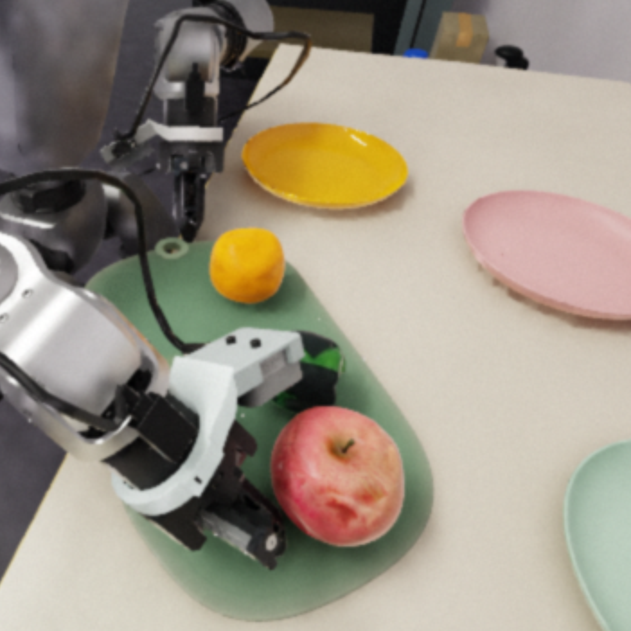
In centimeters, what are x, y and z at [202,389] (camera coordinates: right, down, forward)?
(-6.0, 3.6, 25.7)

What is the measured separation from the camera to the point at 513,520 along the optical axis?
0.378m

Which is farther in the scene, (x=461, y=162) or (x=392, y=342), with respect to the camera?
(x=461, y=162)

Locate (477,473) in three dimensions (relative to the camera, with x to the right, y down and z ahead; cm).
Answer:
(9.6, 10.2, 39.6)

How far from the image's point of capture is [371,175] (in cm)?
65.4

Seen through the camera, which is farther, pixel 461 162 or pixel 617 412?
pixel 461 162

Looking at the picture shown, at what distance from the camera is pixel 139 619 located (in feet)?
0.920

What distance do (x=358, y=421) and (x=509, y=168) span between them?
20.54 inches

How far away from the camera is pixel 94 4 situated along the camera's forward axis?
396 mm

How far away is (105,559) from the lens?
0.295 m

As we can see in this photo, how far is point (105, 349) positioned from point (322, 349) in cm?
19.0

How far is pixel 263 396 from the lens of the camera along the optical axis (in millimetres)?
271

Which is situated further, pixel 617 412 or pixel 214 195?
pixel 214 195

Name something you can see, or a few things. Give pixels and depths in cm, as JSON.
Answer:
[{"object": "yellow plate", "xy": [376, 169], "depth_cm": 66.4}, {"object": "orange fruit", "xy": [259, 259], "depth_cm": 41.7}, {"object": "pink plate", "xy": [590, 265], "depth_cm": 58.6}, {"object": "pink apple", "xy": [315, 470], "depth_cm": 28.8}]

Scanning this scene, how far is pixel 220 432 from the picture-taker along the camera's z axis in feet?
0.797

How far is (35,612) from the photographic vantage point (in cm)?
26.7

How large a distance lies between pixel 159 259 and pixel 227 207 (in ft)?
0.416

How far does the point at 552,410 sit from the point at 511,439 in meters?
0.048
